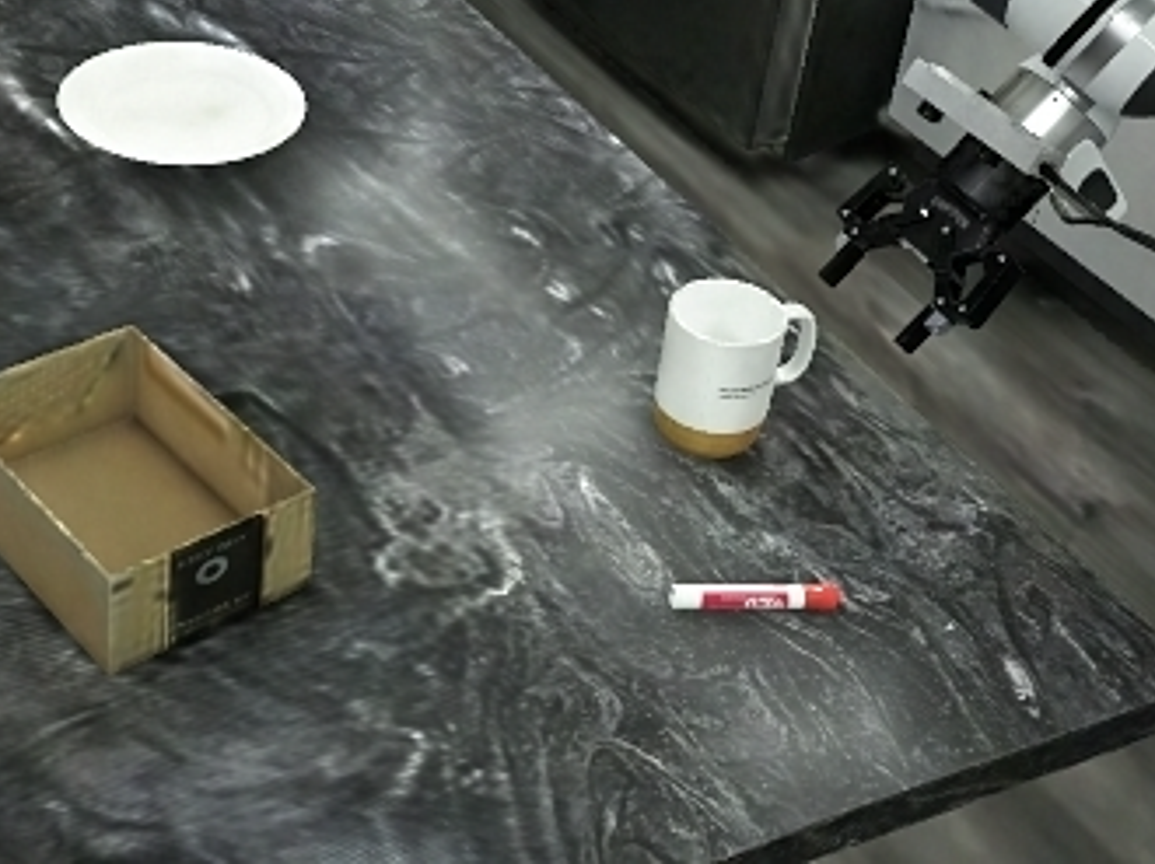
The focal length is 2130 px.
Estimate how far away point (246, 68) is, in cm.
205.6
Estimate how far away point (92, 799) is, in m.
1.310
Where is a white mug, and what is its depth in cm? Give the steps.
Position in the image: (694, 418)
Endpoints: (719, 457), (748, 283)
Size in the image = sqrt((748 - 719)^2 + (457 - 283)^2) = 176 px
Physical size: about 13.5 cm
Distance from the camera = focal length * physical size / size in the image = 2130 * 13.5 / 176 = 163.4 cm
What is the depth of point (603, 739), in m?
1.384
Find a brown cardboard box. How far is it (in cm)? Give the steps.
Position in the image: (71, 505)
Endpoints: (24, 580), (219, 403)
Size in the image = sqrt((219 - 24)^2 + (580 - 403)^2) = 263 px
Physical size: about 18.4 cm
Distance from the camera = focal length * physical size / size in the image = 2130 * 18.4 / 263 = 149.0 cm
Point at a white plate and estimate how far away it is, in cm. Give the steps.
Position in the image: (180, 89)
Endpoints: (56, 103), (304, 103)
Size in the image = 304 - 56 = 248 px
Physical size: about 23.0 cm
Distance from the camera = focal length * physical size / size in the image = 2130 * 23.0 / 248 = 197.5 cm
